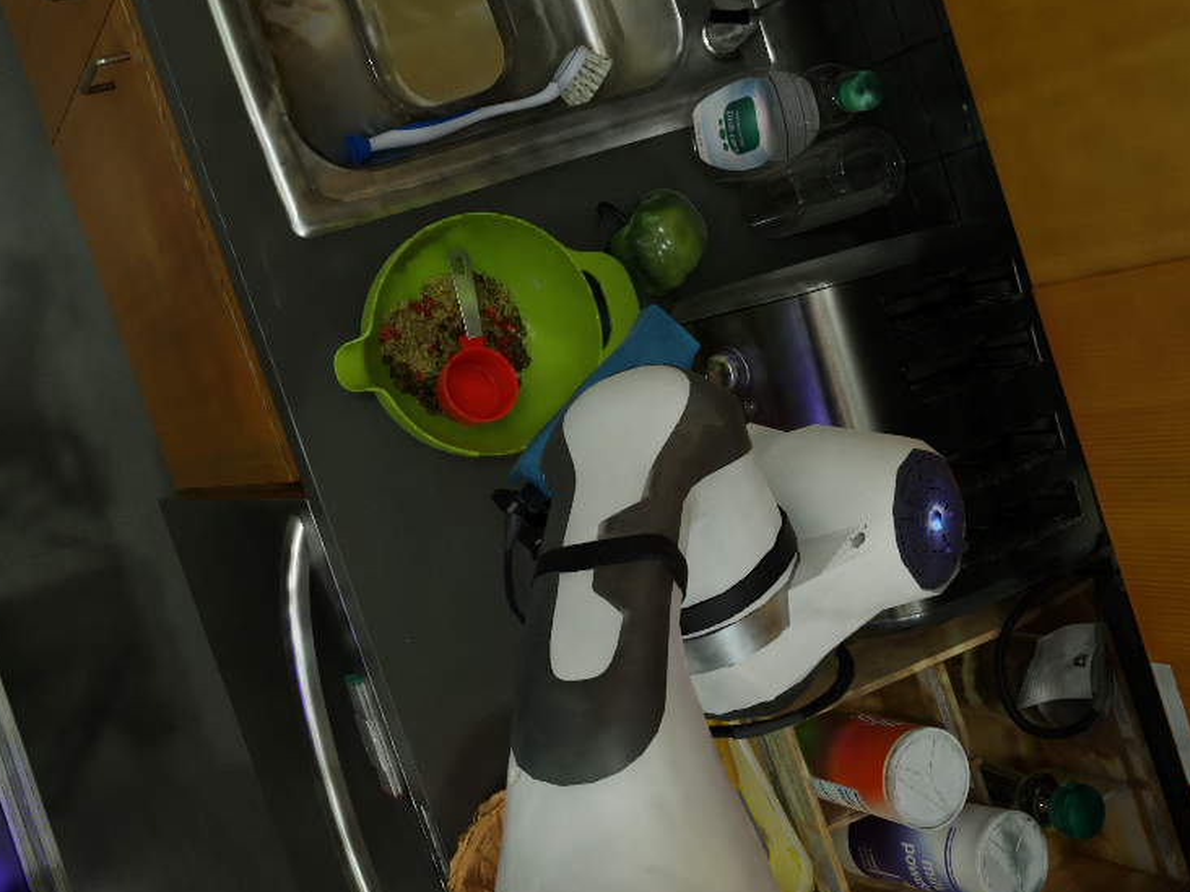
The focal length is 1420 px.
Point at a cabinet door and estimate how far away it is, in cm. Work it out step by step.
Position in the image: (160, 252)
Edges: (86, 68), (236, 485)
Size in the image = √((236 − 86)² + (485 − 68)²) = 443 px
True size ≈ 43.6 cm
Distance from the camera = focal length × true size ÷ size in the image = 1420 × 43.6 ÷ 443 = 139.8 cm
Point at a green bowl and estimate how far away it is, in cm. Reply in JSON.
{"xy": [551, 377], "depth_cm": 113.9}
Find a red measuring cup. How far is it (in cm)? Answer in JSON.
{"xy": [473, 374], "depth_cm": 113.0}
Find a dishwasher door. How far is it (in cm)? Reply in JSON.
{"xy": [260, 652], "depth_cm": 148.7}
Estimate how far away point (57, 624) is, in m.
1.800
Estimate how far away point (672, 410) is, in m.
0.643
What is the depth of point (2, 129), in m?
1.822
